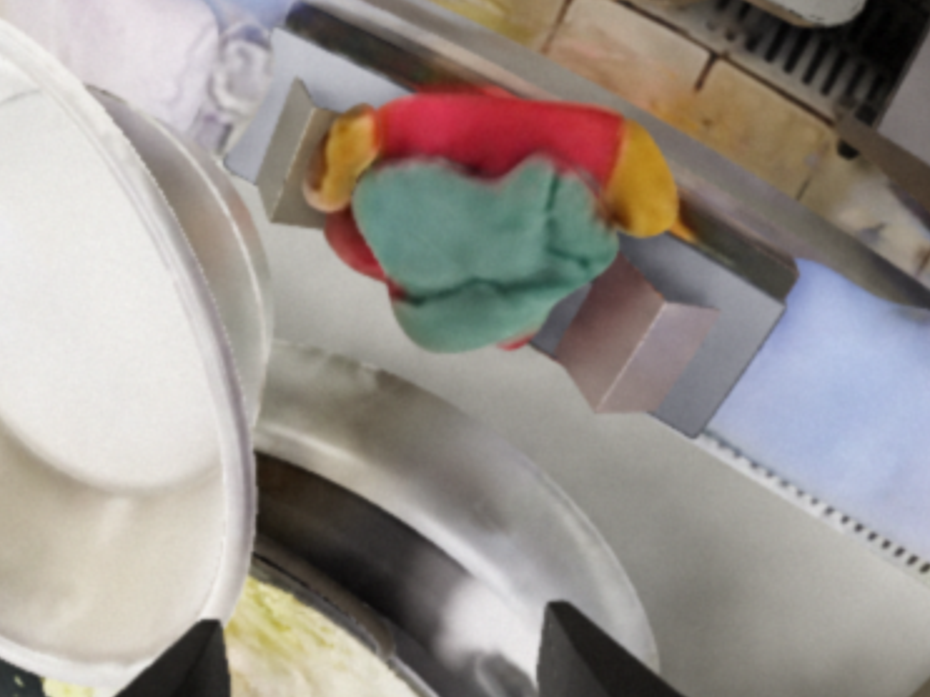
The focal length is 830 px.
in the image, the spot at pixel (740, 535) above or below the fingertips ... above
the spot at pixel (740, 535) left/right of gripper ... right
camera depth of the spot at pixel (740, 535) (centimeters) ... 43.9
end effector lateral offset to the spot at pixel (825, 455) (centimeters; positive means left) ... -20.7
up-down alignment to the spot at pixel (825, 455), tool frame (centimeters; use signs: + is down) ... 10.1
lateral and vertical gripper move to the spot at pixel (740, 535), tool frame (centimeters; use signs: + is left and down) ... (-21.3, 19.7)
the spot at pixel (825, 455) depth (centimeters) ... 33.9
